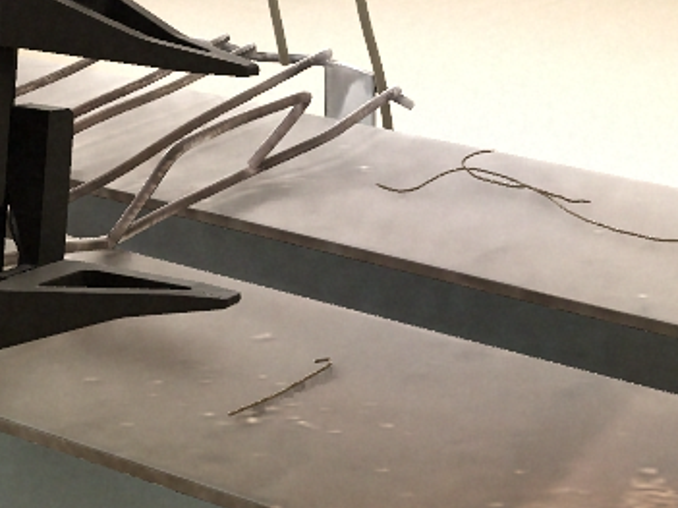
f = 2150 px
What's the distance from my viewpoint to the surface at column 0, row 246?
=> That's 73.0 cm.
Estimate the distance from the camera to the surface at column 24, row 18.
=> Around 64.9 cm.
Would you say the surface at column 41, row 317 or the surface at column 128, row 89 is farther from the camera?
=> That's the surface at column 128, row 89.
